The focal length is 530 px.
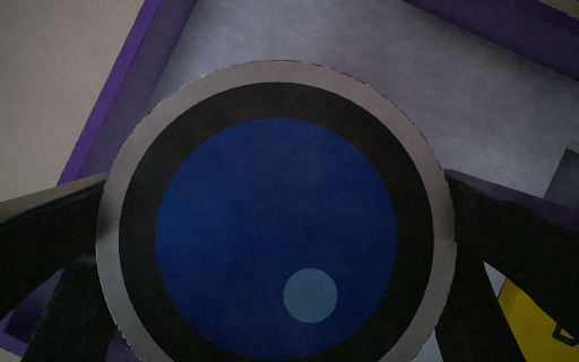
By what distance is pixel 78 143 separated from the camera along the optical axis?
0.128 meters

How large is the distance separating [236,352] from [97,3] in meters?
0.152

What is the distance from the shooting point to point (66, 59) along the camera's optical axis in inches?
7.38

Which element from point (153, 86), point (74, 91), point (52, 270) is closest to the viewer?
point (52, 270)

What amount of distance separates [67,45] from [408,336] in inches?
6.35

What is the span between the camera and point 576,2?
0.611 ft

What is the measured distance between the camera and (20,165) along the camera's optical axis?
187mm

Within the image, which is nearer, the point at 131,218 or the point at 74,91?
the point at 131,218

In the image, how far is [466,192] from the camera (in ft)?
0.245

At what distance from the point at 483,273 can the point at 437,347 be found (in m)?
0.072

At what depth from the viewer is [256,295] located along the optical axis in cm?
7.9

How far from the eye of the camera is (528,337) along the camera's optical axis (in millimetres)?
144

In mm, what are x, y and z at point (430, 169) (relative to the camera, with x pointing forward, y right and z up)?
(80, 21, 2)

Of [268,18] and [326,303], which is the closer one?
[326,303]

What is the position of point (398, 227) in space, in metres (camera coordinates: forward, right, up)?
(0.079, 0.016, -0.007)

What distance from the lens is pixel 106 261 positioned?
7.9 centimetres
